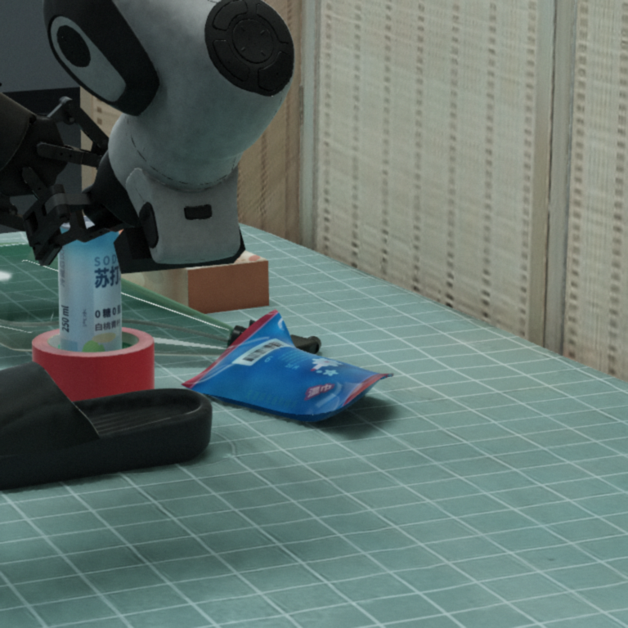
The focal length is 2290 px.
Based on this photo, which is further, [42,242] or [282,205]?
[282,205]

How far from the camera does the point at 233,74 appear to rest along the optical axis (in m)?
1.519

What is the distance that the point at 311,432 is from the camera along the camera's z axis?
1.816 metres

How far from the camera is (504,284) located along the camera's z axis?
2184mm

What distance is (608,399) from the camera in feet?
6.274

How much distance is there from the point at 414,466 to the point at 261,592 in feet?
0.944

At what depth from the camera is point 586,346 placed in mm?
2070

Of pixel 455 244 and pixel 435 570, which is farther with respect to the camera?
pixel 455 244

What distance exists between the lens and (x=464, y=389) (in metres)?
1.938

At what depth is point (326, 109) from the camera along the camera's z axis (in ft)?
8.047

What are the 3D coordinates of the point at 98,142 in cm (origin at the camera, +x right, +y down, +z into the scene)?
(-20.2, -16.1, 214.8)

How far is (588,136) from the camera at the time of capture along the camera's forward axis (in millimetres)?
2033

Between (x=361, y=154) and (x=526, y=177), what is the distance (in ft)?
1.009

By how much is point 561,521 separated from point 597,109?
523mm

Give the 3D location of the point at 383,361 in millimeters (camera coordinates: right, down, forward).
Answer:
(61, 42, 2023)

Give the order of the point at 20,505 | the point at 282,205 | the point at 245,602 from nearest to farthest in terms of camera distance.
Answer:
the point at 245,602, the point at 20,505, the point at 282,205

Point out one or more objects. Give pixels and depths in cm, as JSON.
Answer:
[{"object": "black slipper", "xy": [42, 413], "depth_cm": 167.0}]

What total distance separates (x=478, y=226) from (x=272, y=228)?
0.426 m
